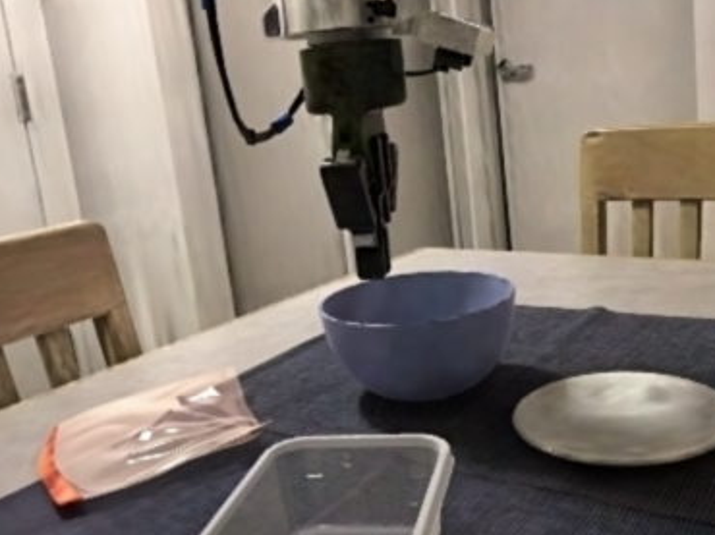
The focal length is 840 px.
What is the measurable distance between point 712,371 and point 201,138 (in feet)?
6.46

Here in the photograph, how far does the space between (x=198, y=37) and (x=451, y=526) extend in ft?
7.06

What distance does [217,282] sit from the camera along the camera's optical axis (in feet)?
8.11

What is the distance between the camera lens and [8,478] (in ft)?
1.96

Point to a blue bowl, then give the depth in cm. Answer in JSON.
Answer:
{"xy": [414, 346], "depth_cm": 57.4}

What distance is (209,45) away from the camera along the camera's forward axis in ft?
7.95

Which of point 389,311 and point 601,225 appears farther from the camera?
point 601,225

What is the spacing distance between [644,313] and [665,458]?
12.87 inches

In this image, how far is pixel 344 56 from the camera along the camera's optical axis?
57.6 cm

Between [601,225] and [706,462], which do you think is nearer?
[706,462]

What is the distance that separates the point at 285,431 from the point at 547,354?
9.06 inches

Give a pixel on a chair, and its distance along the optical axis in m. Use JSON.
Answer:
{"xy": [646, 170], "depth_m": 1.095}

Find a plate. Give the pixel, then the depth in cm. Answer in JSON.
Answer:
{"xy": [661, 429], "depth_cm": 52.3}

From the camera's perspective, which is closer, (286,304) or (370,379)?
(370,379)

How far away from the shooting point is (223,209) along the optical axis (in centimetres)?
249.8

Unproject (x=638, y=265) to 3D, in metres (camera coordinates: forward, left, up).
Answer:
(0.947, -0.321, 0.002)

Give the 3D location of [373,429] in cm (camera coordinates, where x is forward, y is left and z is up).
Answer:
(59.1, -1.2, -11.3)

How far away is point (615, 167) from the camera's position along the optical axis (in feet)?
3.67

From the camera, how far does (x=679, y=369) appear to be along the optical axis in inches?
24.60

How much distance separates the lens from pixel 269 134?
2.108 feet
